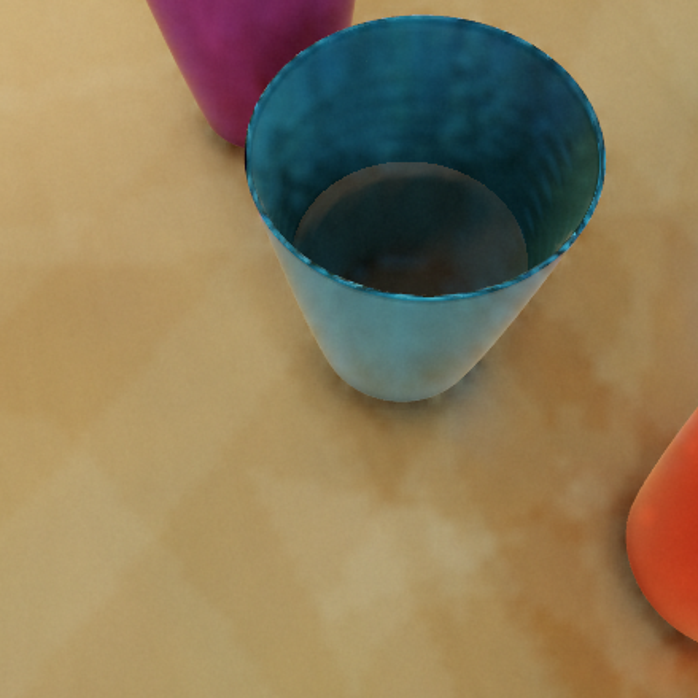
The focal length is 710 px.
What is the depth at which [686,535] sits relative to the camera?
14.7 cm

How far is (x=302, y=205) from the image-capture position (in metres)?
0.20

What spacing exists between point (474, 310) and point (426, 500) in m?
0.08

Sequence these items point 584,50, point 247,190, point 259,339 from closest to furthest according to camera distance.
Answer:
point 259,339
point 247,190
point 584,50

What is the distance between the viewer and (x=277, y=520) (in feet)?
0.67

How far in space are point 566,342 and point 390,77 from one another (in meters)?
0.10

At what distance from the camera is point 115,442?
0.22 metres

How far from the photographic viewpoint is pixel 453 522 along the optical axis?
0.20 m

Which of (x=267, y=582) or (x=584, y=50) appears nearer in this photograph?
(x=267, y=582)

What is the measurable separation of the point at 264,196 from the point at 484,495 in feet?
0.35

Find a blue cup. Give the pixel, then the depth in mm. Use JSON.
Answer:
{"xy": [482, 139], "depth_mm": 191}

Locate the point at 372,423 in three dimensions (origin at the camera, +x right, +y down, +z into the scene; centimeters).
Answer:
(0.7, 2.3, 21.8)

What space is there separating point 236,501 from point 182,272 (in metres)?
0.08

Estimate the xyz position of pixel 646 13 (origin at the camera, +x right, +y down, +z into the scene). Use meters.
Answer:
(0.118, -0.134, 0.291)

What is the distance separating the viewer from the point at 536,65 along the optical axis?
6.50 inches

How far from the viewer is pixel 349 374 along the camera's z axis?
204mm

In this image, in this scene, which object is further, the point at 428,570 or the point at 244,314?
the point at 244,314

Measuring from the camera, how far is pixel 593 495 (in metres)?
0.21
